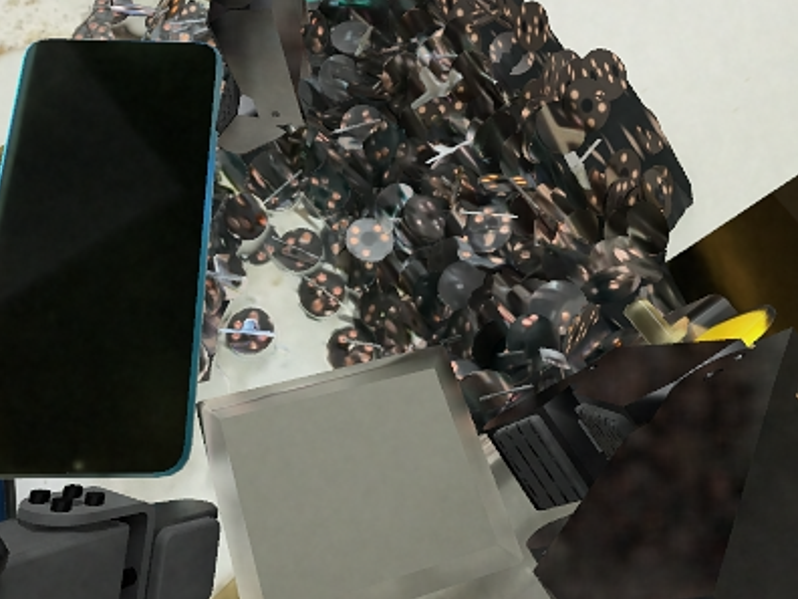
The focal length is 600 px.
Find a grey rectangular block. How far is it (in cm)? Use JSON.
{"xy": [418, 493], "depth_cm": 14.0}
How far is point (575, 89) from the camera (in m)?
0.276
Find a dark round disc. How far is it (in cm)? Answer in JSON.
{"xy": [246, 218], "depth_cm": 32.2}
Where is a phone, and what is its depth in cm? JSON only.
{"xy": [115, 311], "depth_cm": 19.7}
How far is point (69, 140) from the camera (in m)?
0.216
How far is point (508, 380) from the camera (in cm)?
26.4
